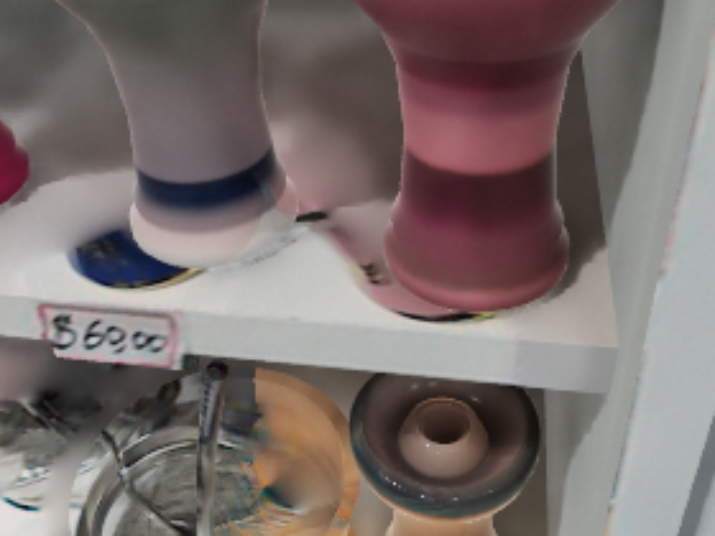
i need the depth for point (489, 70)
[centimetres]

The depth is 14.0 centimeters.

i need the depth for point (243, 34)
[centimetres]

The depth is 16.5 centimeters.

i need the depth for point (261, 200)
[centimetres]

The depth is 19.0 centimeters.

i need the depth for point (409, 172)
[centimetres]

The depth is 16.9 centimeters.

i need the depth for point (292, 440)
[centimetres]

The depth is 33.8 centimeters.

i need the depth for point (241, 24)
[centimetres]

The depth is 16.2 centimeters.

